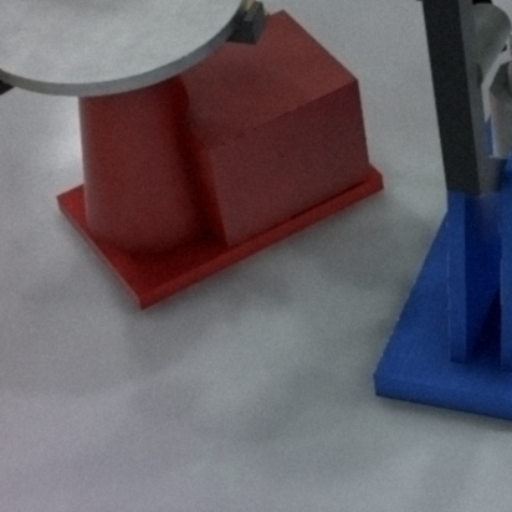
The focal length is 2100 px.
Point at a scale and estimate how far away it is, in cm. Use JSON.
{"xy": [245, 137], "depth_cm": 78.4}
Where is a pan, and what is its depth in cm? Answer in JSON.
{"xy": [95, 13], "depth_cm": 75.2}
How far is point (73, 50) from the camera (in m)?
0.737
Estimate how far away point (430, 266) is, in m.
0.790
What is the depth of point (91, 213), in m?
0.815
